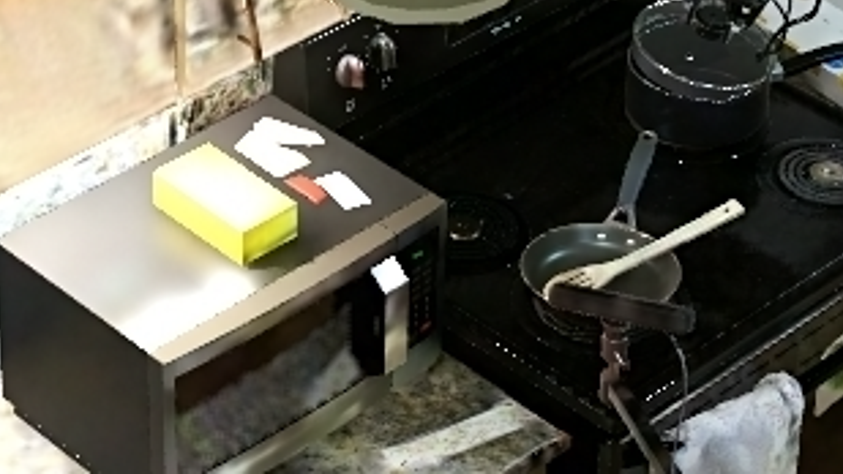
Which is farther away in this picture, the black microwave at column 195, row 396 or the pot? Answer: The pot
what is distance between the stove burner coil at column 830, row 181 and the black microwave at column 195, row 396 Answer: 110 centimeters
What is the longest measurement of the yellow box at column 235, row 211? Answer: 18 centimeters
I'm curious how wide the yellow box at column 235, row 211 is. Answer: 11 centimeters
